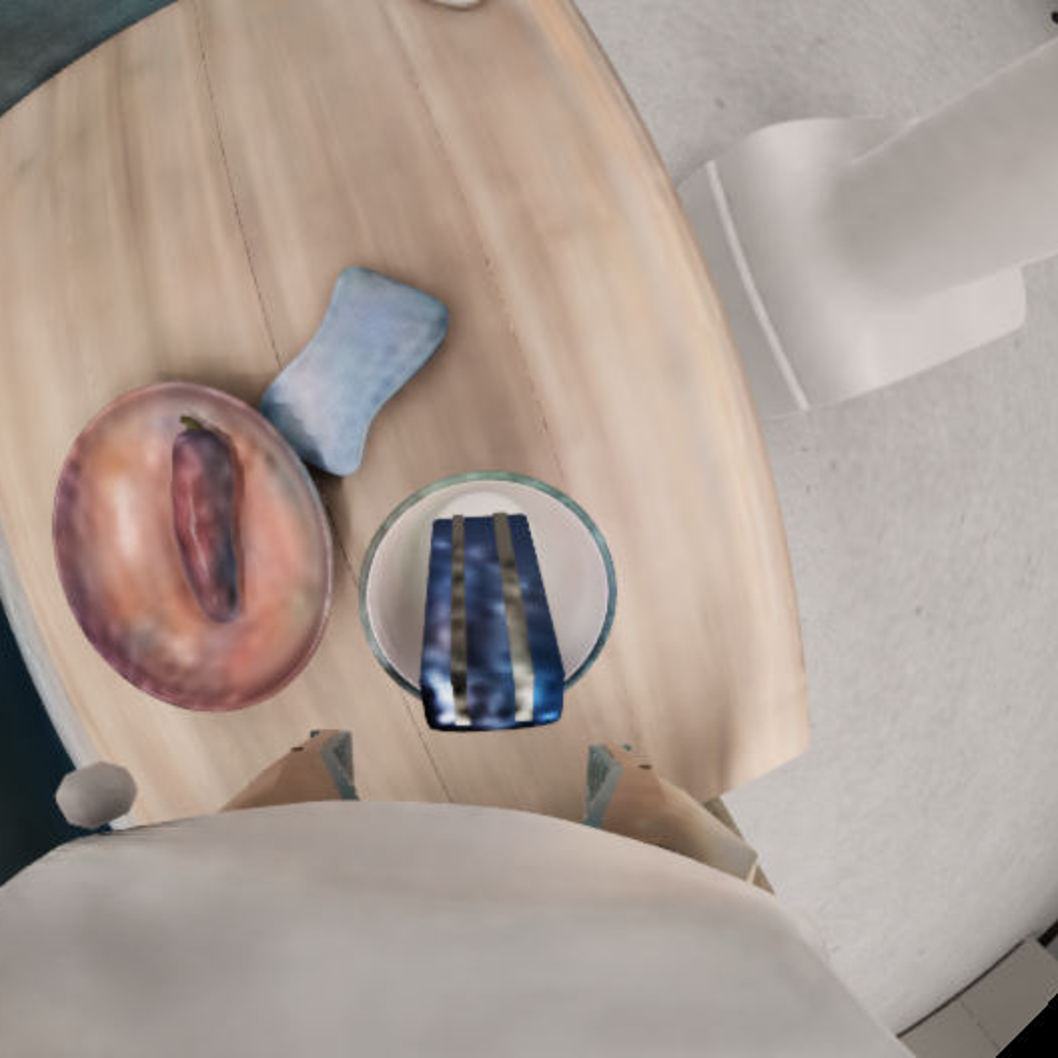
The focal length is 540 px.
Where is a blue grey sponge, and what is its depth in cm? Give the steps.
Position in the image: (353, 333)
Endpoints: (310, 341), (394, 394)
Apparent size = √((394 − 310)² + (394 − 341)²) = 99 px
Actual size ≈ 6.1 cm
Depth = focal length × actual size ÷ apparent size = 540 × 6.1 ÷ 99 = 33.3 cm
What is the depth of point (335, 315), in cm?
30.5
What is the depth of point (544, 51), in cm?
30.6
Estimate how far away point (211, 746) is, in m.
0.35
